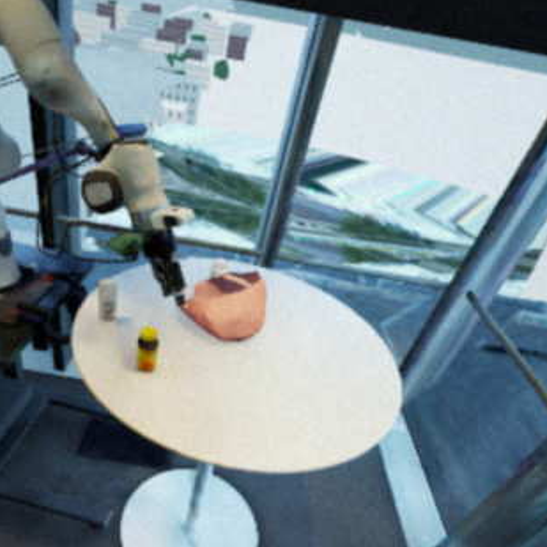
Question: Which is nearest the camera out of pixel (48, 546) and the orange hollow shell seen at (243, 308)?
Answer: It's the orange hollow shell seen at (243, 308).

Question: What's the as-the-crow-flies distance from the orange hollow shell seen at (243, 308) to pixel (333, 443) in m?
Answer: About 0.40 m.

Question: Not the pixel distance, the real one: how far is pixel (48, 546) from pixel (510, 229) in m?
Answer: About 2.31 m.

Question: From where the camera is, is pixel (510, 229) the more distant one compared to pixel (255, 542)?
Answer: Yes

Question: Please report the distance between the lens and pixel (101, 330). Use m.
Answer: Roughly 1.06 m from the viewpoint.

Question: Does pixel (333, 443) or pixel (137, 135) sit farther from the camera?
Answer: Pixel (137, 135) is farther.

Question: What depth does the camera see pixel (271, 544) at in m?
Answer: About 1.70 m.

